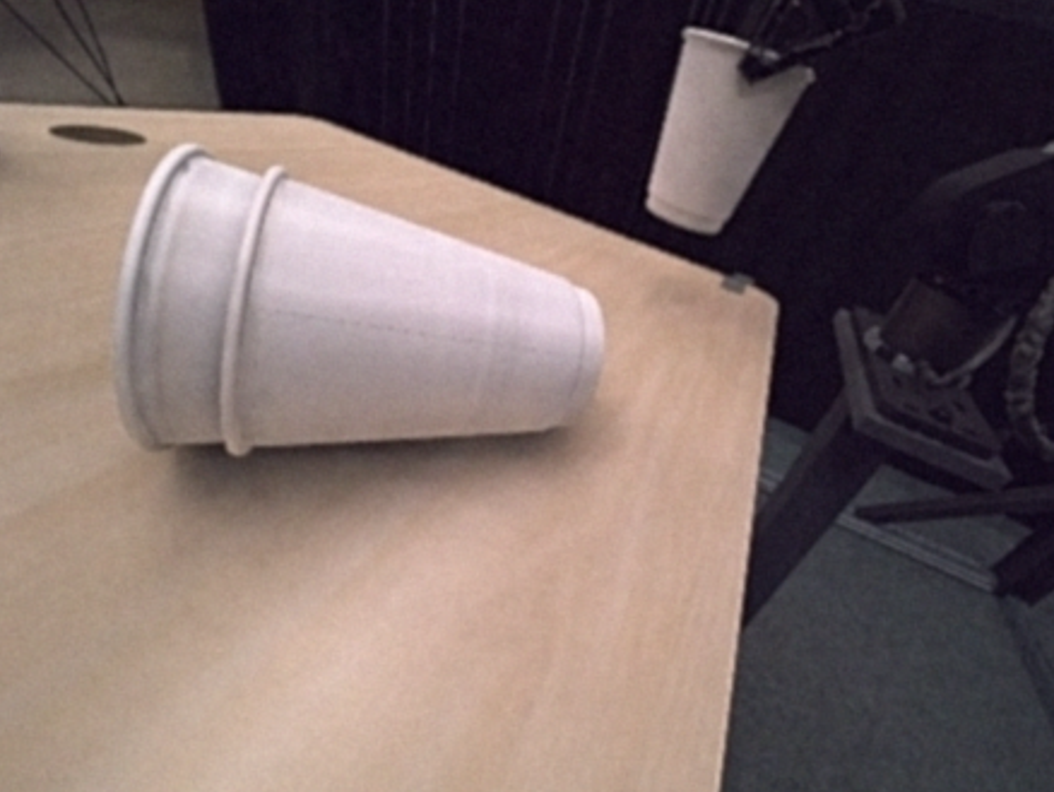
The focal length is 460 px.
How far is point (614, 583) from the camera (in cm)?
14.6
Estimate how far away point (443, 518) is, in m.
0.150
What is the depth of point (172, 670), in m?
0.101
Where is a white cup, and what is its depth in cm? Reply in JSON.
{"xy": [350, 321], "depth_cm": 12.1}
